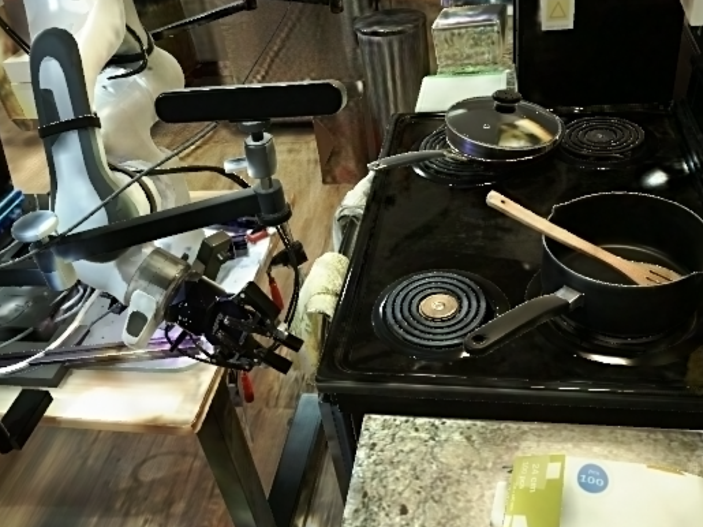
[request] Need the closer of the stove burner coil at pixel x=441, y=302 and the frying pan at pixel x=440, y=153 to the camera.
[reply] The stove burner coil, by the look of it.
[request] For the log: distance between the wooden utensil at pixel x=542, y=225 and the box-shaped container at pixel x=470, y=23?
[reply] Estimated: 1.0 m.
[request] Report the point-to-point distance between the stove burner coil at pixel x=441, y=302 and the frying pan at pixel x=440, y=153.
[reply] Around 0.3 m.
[request] How far off is the box-shaped container at pixel x=470, y=23 from whoever took this picture?
[reply] Maybe 1.7 m.
